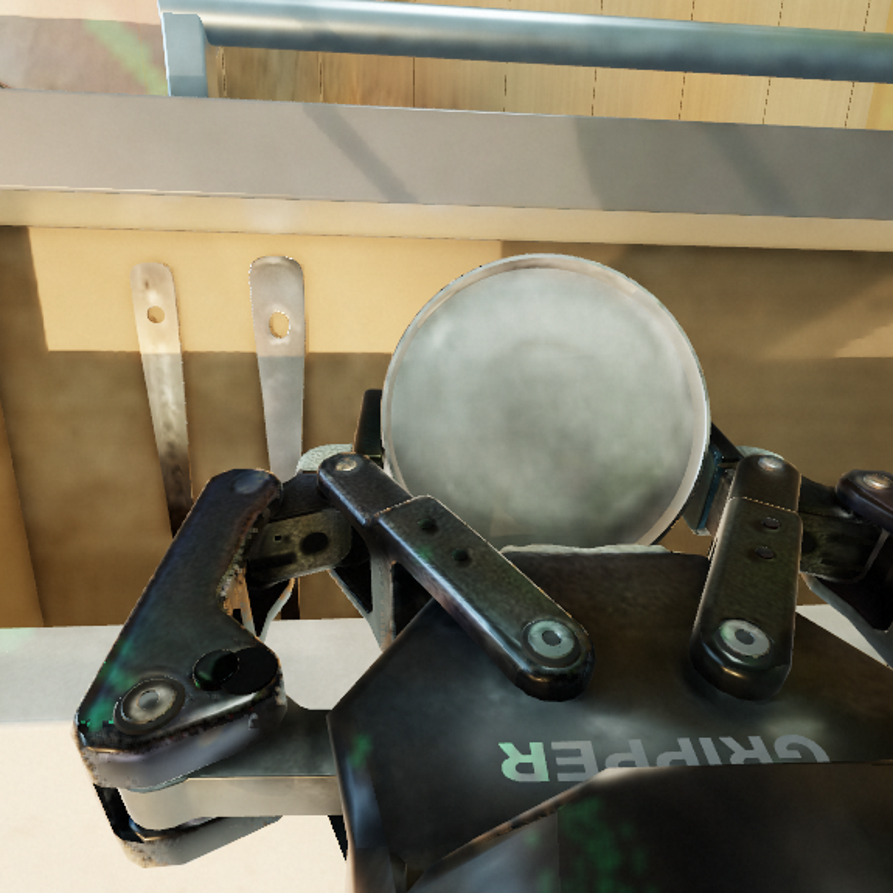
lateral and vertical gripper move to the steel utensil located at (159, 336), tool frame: 15.5 centimetres to the left; 2.0 centimetres down.
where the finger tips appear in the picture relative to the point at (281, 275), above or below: Below.
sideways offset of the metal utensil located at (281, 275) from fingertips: 9.4 centimetres to the left.
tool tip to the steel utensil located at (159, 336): 20.0 centimetres.
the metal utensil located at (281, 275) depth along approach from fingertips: 13.6 centimetres.
